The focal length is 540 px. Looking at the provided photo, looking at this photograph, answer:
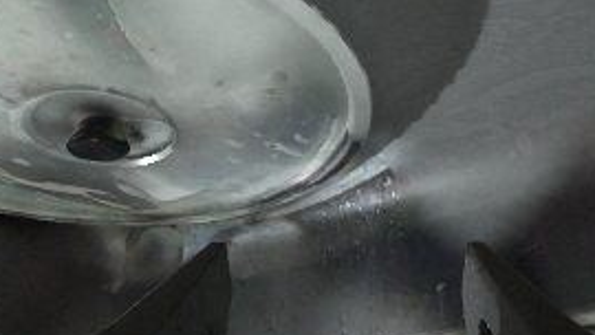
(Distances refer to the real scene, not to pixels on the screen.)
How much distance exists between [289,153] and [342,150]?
35mm

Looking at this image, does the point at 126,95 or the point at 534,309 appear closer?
the point at 534,309

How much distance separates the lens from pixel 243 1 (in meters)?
0.238

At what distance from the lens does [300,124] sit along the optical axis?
1.076 feet

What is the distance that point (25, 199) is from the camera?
421mm

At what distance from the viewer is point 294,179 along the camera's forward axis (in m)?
0.406

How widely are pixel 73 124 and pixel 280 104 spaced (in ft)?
0.383

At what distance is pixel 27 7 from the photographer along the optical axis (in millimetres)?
237

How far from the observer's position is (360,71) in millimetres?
276

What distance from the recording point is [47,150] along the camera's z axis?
0.342 metres

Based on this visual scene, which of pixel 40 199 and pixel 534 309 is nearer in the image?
pixel 534 309

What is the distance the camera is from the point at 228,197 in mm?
427

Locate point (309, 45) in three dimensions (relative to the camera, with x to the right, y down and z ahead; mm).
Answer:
(7, -62, 265)

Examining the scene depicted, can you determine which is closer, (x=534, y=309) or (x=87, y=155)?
(x=534, y=309)

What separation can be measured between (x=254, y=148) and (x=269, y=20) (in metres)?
0.115

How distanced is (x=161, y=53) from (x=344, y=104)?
0.353ft

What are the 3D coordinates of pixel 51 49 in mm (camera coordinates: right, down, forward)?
(-110, -55, 257)
